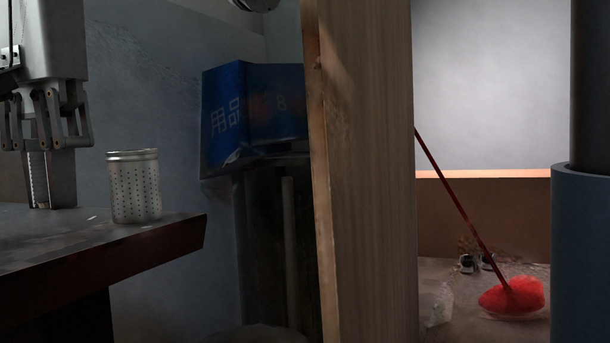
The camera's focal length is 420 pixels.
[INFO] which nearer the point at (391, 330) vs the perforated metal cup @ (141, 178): The perforated metal cup @ (141, 178).
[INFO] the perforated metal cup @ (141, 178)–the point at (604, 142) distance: 287 millimetres.
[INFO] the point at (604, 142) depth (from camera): 215 millimetres.
